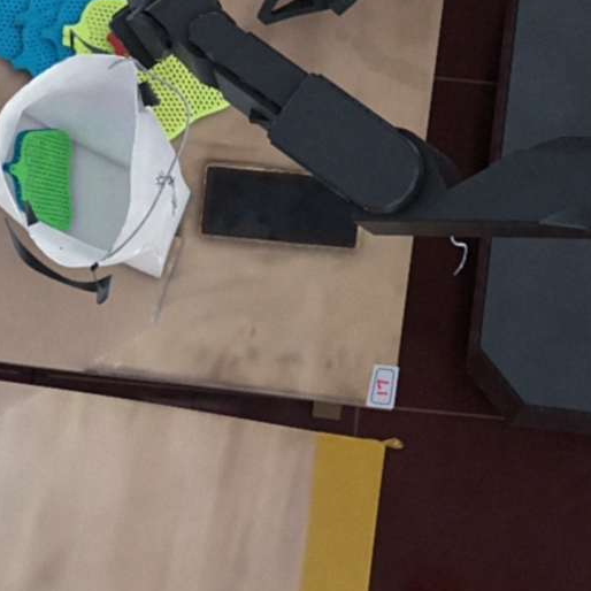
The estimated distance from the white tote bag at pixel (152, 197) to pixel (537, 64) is 0.91 meters.
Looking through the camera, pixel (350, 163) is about 4.15 meters away.
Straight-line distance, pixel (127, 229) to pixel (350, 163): 0.25 meters.
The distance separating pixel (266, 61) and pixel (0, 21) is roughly 0.41 meters.
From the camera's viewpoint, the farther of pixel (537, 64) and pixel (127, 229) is pixel (537, 64).
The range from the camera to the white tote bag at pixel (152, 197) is 4.27 meters.
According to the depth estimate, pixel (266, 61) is 4.24 meters from the camera.
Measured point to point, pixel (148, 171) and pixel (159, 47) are 0.14 meters apart.
